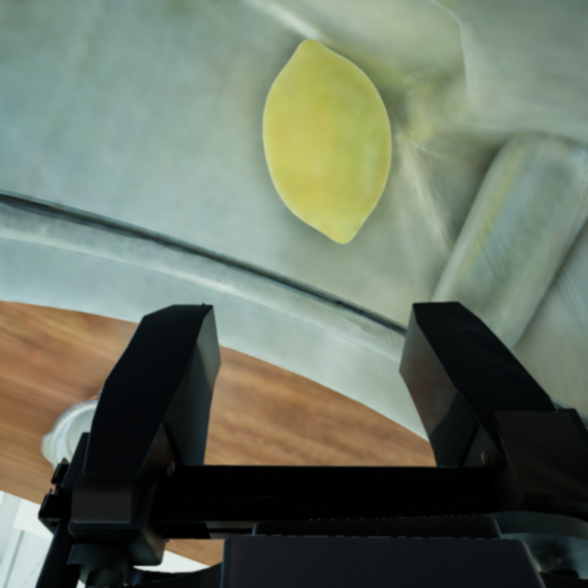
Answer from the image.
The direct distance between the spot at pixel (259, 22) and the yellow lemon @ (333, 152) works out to 58 mm.
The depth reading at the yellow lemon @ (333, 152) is 126 mm.
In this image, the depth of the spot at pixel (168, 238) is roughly 163 mm.
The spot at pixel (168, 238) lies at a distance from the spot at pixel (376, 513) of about 119 mm.
